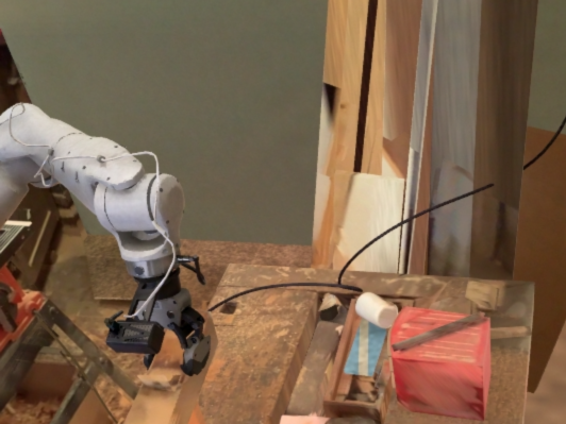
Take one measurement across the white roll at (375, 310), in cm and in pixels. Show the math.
True span ≈ 5.3 cm
Opposite edges: (370, 321), (382, 297)
Span in the image = √((382 − 370)² + (321 − 297)²) = 27 px
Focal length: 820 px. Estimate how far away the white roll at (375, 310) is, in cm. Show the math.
Distance = focal length × true span ÷ span in the image = 820 × 5.3 ÷ 27 = 161.0 cm
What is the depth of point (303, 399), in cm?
152.2
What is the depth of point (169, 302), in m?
1.12
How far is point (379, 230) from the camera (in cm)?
183.9
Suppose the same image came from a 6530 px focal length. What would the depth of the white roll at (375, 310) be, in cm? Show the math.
Distance = focal length × true span ÷ span in the image = 6530 × 5.3 ÷ 27 = 1281.8 cm
